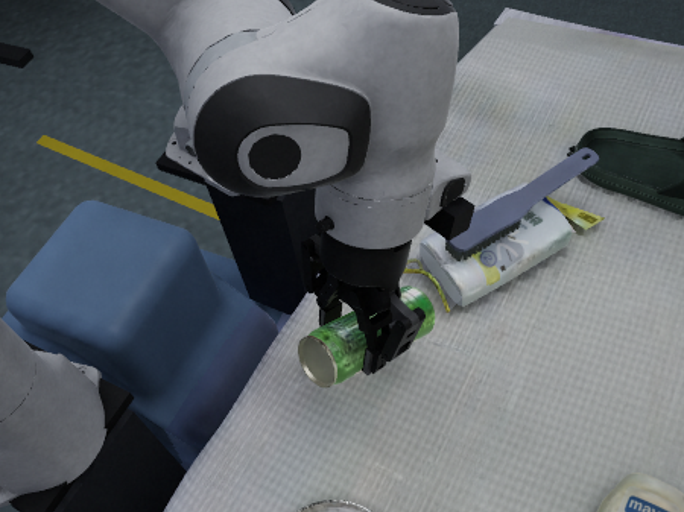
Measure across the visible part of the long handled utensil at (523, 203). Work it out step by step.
Physical size ~ 21.1 cm
Opposite edges: (447, 250), (598, 158)
Size in the image = sqrt((598 - 447)**2 + (250 - 158)**2) = 177 px
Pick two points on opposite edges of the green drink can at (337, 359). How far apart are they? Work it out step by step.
Physical size ~ 5.5 cm
Opposite edges: (321, 326), (347, 378)
Size in the image = sqrt((347 - 321)**2 + (378 - 326)**2) = 58 px
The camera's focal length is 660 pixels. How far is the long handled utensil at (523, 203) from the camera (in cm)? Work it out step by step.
Depth = focal length * physical size / size in the image = 660 * 21.1 / 177 = 78.7 cm
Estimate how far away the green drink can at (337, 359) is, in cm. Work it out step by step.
Depth = focal length * physical size / size in the image = 660 * 5.5 / 58 = 62.6 cm
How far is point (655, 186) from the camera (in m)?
0.84
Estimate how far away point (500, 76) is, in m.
1.00
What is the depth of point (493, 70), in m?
1.01
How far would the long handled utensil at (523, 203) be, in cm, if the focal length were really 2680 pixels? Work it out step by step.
Depth = focal length * physical size / size in the image = 2680 * 21.1 / 177 = 319.5 cm
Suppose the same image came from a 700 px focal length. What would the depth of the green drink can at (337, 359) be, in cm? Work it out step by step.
Depth = focal length * physical size / size in the image = 700 * 5.5 / 58 = 66.4 cm
